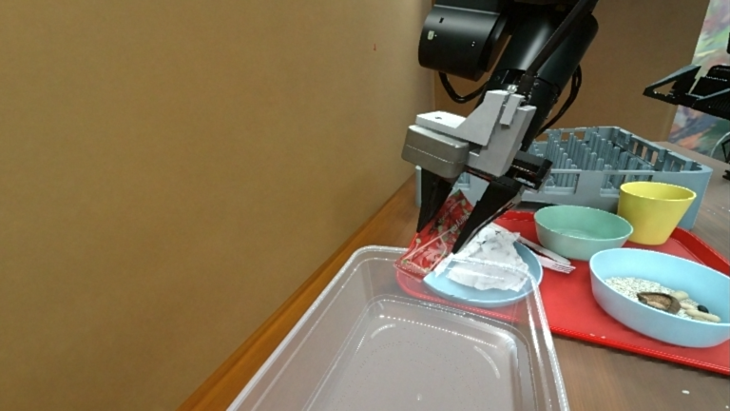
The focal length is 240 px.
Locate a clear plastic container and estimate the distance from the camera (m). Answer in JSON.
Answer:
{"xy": [489, 366], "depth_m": 0.247}

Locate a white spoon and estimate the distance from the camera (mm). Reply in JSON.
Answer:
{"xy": [533, 245], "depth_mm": 409}

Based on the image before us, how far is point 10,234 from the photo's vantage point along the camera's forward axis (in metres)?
0.16

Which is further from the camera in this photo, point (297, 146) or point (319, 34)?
point (319, 34)

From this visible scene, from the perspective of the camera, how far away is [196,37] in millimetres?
255

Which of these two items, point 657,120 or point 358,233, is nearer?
point 358,233

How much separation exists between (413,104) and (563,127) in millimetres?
636

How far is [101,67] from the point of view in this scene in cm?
19.6

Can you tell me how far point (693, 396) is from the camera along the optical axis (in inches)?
8.38

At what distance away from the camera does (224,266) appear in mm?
296

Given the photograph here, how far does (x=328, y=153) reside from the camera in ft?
1.51

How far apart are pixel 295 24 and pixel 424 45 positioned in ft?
0.83

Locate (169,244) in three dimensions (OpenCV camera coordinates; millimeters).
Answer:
(-197, 40, 245)

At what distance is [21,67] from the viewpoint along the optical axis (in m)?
0.16

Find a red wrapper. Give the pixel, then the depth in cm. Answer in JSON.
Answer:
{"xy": [435, 249], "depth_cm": 23.2}

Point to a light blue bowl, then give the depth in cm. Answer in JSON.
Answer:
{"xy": [673, 276], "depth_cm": 29.5}

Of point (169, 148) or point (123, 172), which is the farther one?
point (169, 148)

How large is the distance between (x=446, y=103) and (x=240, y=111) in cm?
105.7

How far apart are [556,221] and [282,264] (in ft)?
1.61

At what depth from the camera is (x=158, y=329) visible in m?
0.24

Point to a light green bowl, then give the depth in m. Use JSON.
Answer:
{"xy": [576, 224], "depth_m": 0.437}

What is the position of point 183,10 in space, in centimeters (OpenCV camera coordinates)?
(-18.2, -19.5, 24.4)

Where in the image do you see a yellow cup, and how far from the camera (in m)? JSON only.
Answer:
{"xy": [650, 215], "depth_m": 0.363}
